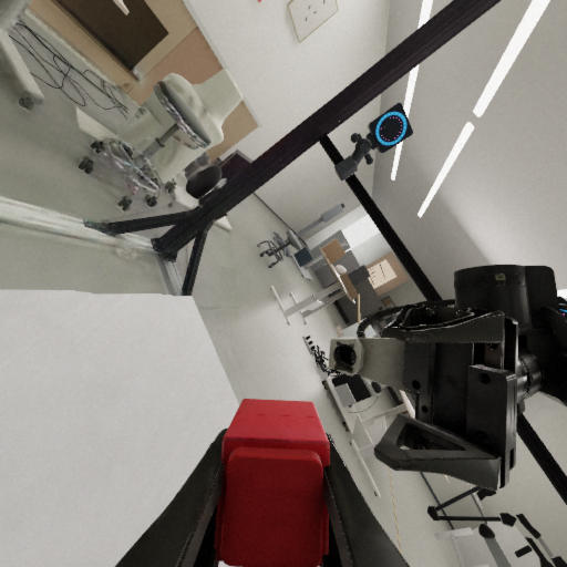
the surface at <450, 398> distance from lens = 18cm
the surface at <90, 501> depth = 18cm
the red toy building block near <287, 507> distance from lens = 7cm
